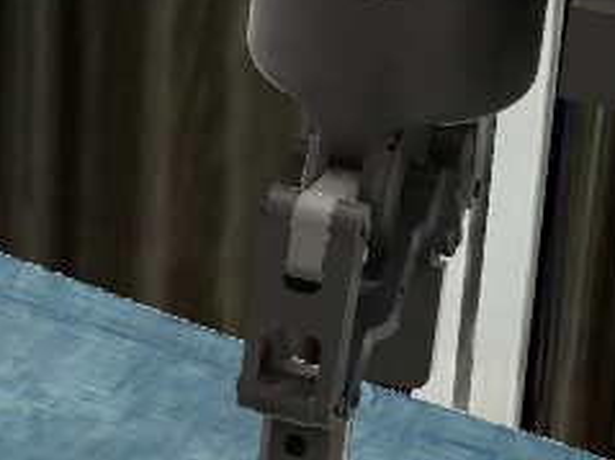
In camera coordinates, the point at (142, 57) has a depth of 7 feet.
Relative to the camera, the point at (55, 170) sits at a depth of 7 feet.
The distance between the lens and the point at (454, 368) is 7 feet.
The point at (57, 52) lies at roughly 7 feet from the camera.
In camera coordinates, the point at (235, 291) has a depth of 7 feet.
Looking through the camera, the point at (27, 253) is about 7 feet away.
